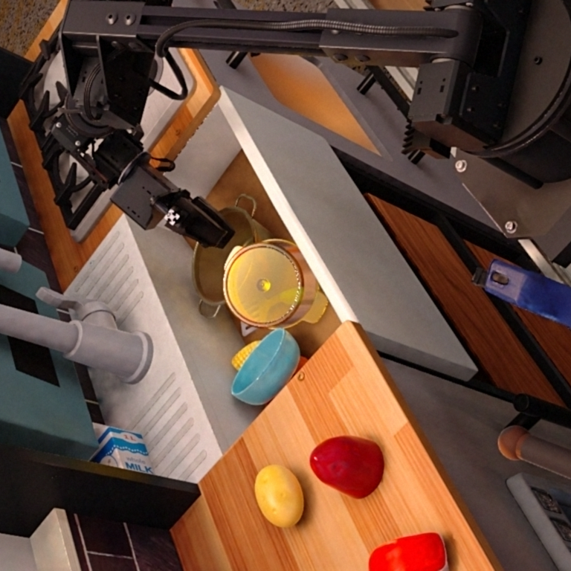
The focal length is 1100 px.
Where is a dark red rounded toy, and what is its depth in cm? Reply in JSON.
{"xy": [355, 462], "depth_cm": 73.5}
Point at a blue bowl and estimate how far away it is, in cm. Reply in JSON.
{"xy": [258, 370], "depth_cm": 98.9}
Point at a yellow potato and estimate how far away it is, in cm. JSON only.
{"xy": [271, 490], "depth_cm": 78.0}
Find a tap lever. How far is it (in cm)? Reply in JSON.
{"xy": [89, 306], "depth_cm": 100.7}
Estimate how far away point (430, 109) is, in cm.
58.7
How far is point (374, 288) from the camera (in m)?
0.90
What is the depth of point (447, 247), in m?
1.21
